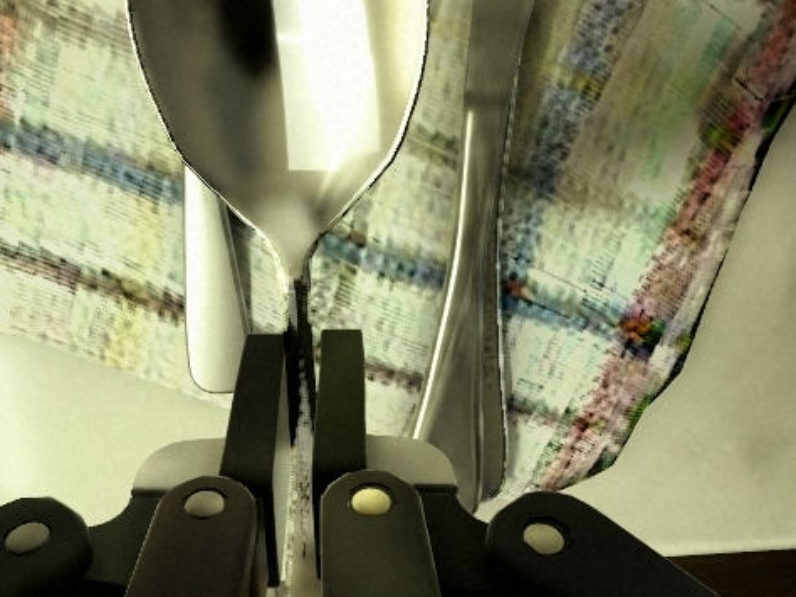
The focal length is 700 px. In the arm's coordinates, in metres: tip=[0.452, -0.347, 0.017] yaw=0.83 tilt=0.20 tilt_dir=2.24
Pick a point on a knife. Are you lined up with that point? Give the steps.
Knife: pixel (499, 24)
Where the gripper would land: (307, 296)
Offset right in the image ≈ 0.043 m
Offset up in the image ≈ 0.064 m
Image right, in the arm's axes = (cos(yaw), sin(yaw)) = (cos(0.83), sin(0.83)) = (0.675, 0.738)
Image up, in the arm's axes = (-sin(yaw), cos(yaw)) = (-0.738, 0.675)
Move = offset right · image right + offset up · image up = 0.043 · (0.675, 0.738) + 0.064 · (-0.738, 0.675) = (-0.018, 0.075) m
New position = tip + move = (0.452, -0.347) + (-0.018, 0.075) = (0.434, -0.272) m
Distance to move = √((-0.018)² + 0.075²) = 0.077 m
Lined up (within 0.02 m)? 0.077 ≥ 0.02, so no
